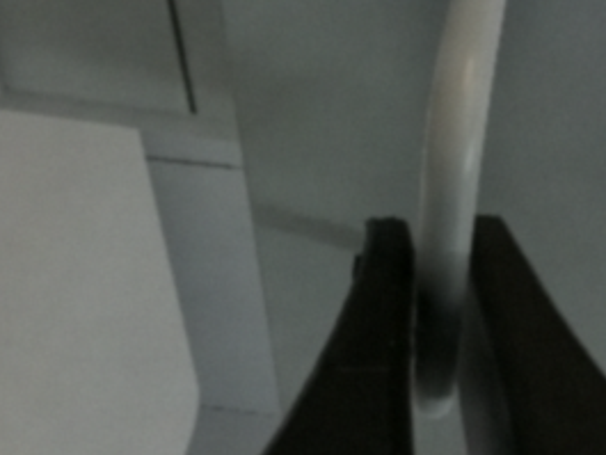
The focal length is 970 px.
Judging by eye, point column 147, row 12 is 332 millimetres from the camera.
Judging by eye, point column 21, row 403 is 654 millimetres from the camera.
Judging by eye, point column 522, row 72 is 125 millimetres from the camera.
